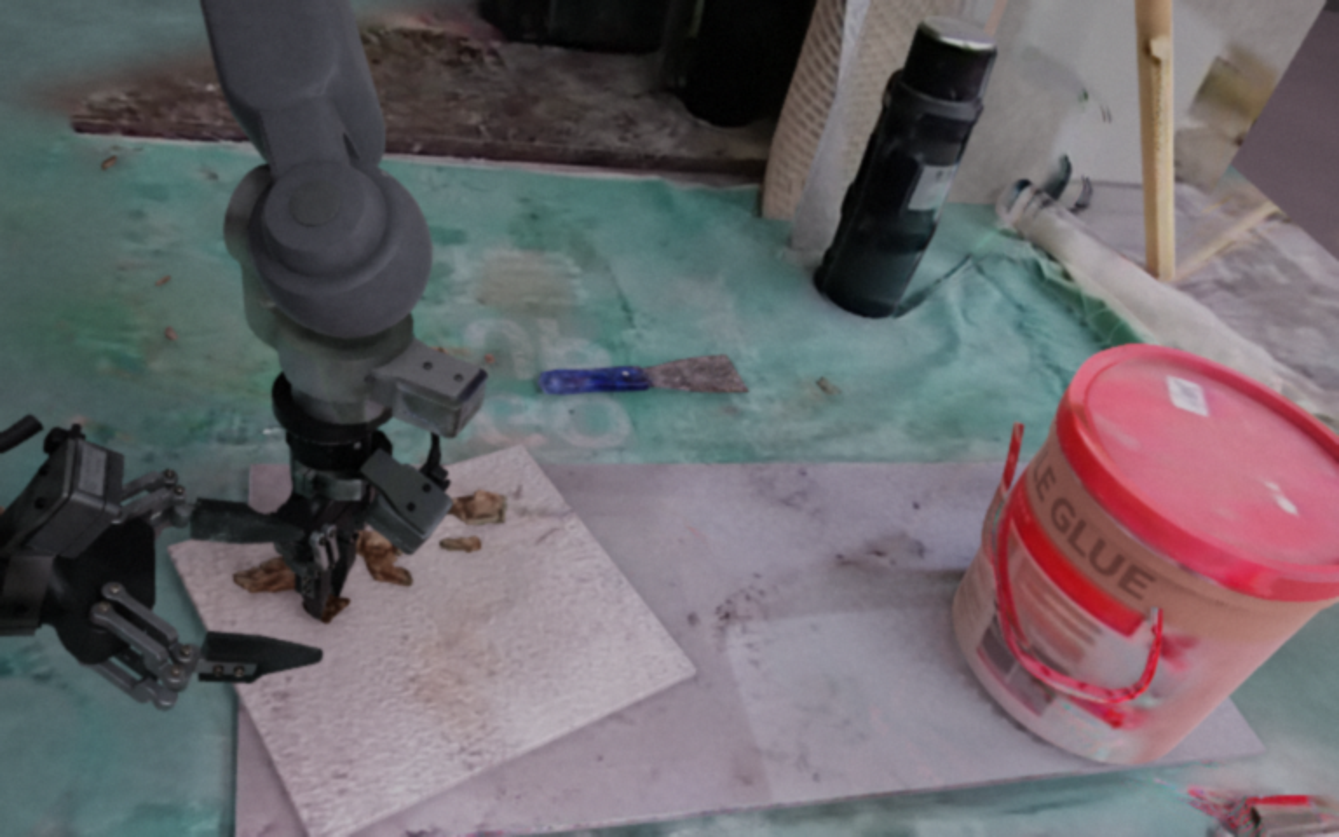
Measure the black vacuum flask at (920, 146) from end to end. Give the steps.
Actual span ≈ 33.8 cm
Edges: (861, 317), (963, 23)
Span in the image = √((963 − 861)² + (317 − 23)²) = 311 px
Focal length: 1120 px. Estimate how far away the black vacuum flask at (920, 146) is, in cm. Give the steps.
Depth = focal length × actual span ÷ span in the image = 1120 × 33.8 ÷ 311 = 121.7 cm
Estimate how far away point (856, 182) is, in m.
1.318
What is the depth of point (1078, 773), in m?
0.868
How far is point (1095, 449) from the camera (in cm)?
75.9
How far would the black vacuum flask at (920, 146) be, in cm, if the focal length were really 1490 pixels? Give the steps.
Depth = focal length × actual span ÷ span in the image = 1490 × 33.8 ÷ 311 = 161.9 cm
